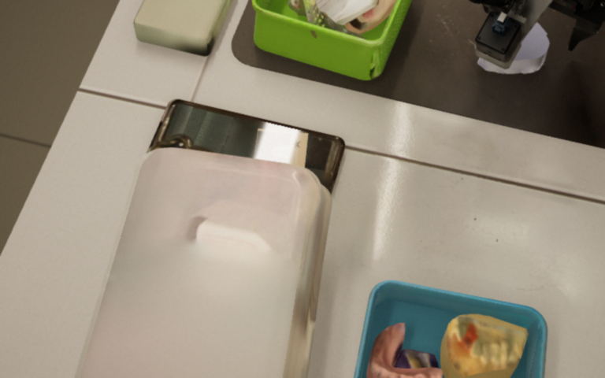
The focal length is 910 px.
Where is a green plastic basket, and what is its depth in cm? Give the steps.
Pixel: (275, 27)
Opposite edges: (253, 40), (395, 40)
Apparent size = 395 − 253 = 142 px
Actual size ≈ 14.0 cm
Depth = focal length × actual size / apparent size = 910 × 14.0 / 142 = 89.7 cm
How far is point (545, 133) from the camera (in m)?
0.88
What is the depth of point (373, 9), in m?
0.92
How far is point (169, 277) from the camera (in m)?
0.66
